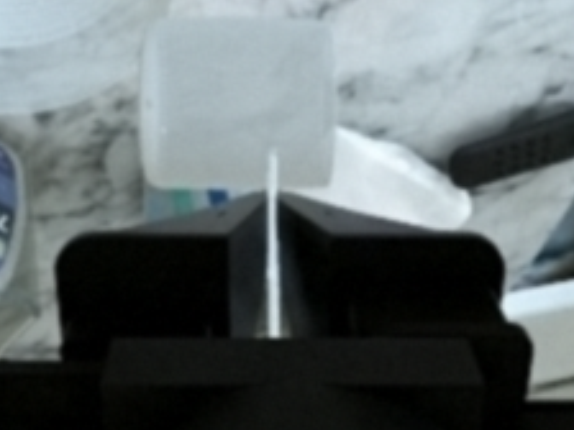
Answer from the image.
Can you tell how far the small translucent cup seen at [265, 70] is from the camera, in millimeters? Leave out the unit. Answer: 204
quick check: point [375, 147] or point [331, 354] closer to cam? Answer: point [331, 354]
Is the distance from the camera to point [88, 428] greater than the distance to point [508, 60]? Answer yes or no. Answer: no
i need the depth for point [506, 103]
Report lengths in millimeters. Leave out the unit. Answer: 564
